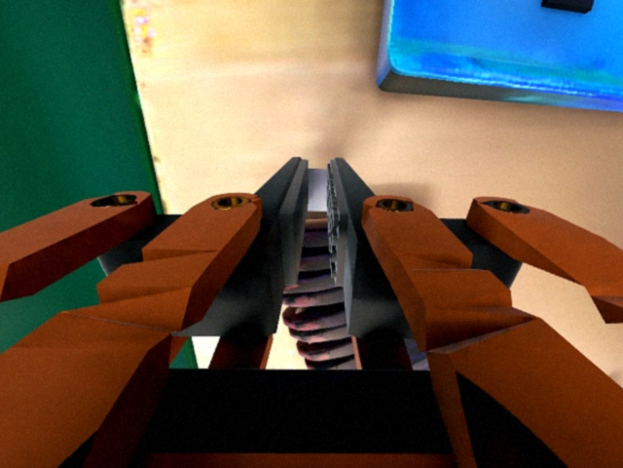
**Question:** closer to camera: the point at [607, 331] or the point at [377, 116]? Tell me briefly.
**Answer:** The point at [377, 116] sits closer.

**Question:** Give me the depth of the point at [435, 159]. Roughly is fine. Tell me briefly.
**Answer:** Its depth is about 5 inches.

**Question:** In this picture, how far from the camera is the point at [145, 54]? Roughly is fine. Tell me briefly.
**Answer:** The camera is 5 inches from the point at [145, 54].

